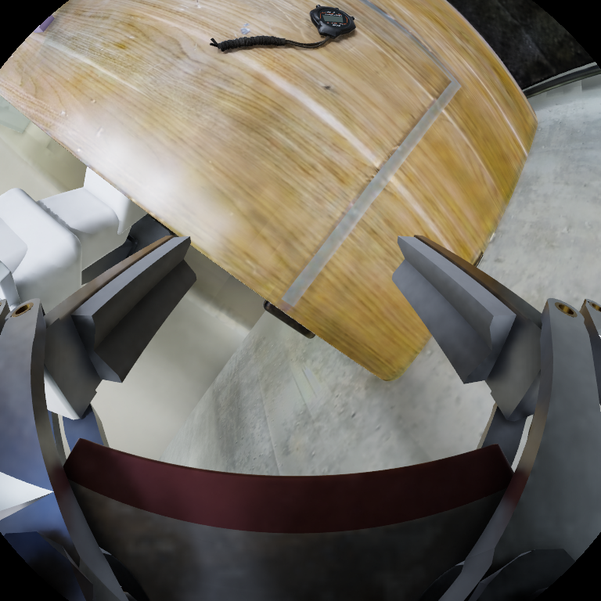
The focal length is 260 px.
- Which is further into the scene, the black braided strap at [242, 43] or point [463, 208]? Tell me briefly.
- Farther: point [463, 208]
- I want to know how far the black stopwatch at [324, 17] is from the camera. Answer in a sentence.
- The black stopwatch at [324, 17] sits about 20.2cm away.
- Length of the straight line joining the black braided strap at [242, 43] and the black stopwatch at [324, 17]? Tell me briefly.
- 12.5cm or so.
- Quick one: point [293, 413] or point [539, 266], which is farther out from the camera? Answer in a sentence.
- Point [293, 413], it's more distant.
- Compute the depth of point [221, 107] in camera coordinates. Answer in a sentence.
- It's 23.2cm away.
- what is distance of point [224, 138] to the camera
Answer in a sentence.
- Its depth is about 24.3cm.
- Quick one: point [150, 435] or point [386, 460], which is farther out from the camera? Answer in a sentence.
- I think point [150, 435].
